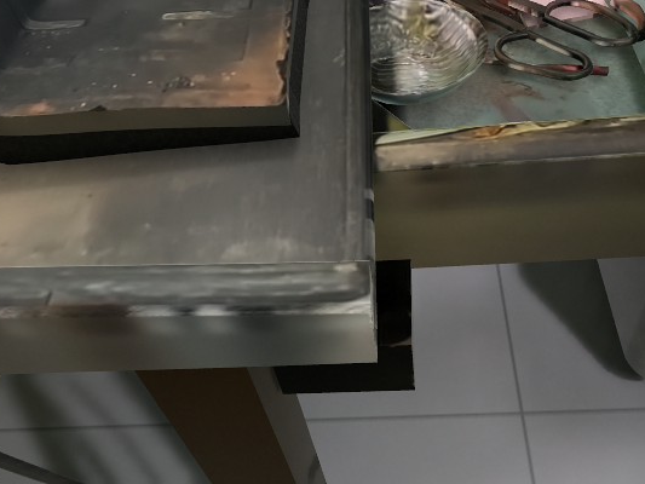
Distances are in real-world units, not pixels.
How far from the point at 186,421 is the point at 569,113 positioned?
0.273 meters

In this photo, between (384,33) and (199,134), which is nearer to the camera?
(199,134)

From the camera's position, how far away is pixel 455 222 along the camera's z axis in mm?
332

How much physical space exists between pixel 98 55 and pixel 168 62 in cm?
3.2

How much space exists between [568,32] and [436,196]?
19.2 cm

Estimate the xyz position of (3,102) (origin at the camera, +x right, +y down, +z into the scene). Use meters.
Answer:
(-0.128, -0.056, 0.281)

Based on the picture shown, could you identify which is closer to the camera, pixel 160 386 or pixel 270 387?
pixel 160 386

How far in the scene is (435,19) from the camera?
44.9cm

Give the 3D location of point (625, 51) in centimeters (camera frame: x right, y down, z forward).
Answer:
(18.9, -11.9, 43.3)

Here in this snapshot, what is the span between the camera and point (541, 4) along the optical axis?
46.8 centimetres

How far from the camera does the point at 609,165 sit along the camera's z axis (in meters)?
0.300

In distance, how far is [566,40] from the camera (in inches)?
17.59

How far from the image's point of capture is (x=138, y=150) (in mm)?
292

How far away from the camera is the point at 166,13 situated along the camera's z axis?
1.034ft

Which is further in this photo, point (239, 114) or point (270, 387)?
point (270, 387)

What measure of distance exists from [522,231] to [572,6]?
0.685 feet

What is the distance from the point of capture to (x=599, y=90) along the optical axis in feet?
1.356
